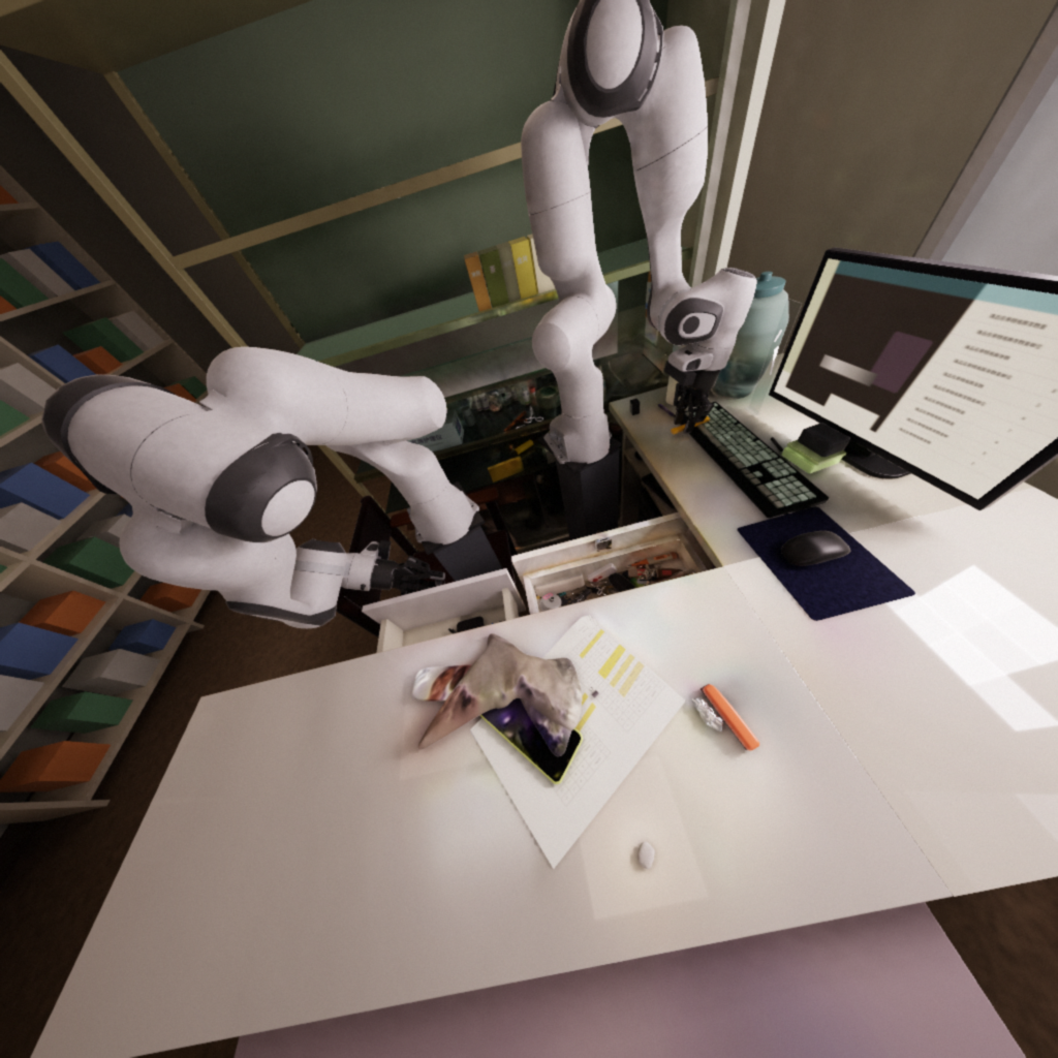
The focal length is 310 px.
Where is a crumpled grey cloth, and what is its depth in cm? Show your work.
Pixel: (524, 673)
Edges: (451, 691), (581, 697)
Size in the image = √((581 − 451)² + (697 − 691)²) = 130 px
Real size ≈ 22.4 cm
Depth = focal length × real size ÷ size in the image = 310 × 22.4 ÷ 130 = 53.4 cm
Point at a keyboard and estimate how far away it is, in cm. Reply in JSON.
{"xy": [764, 484], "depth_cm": 71.7}
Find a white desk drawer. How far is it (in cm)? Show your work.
Pixel: (582, 555)
Edges: (521, 583), (689, 541)
Size in the image = √((689 − 521)² + (583 − 541)²) = 173 px
Real size ≈ 44.4 cm
Depth = focal length × real size ÷ size in the image = 310 × 44.4 ÷ 173 = 79.6 cm
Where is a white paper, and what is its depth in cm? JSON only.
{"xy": [605, 722], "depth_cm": 50.2}
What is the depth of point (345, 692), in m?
0.624
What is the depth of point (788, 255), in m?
1.148
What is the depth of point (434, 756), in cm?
52.3
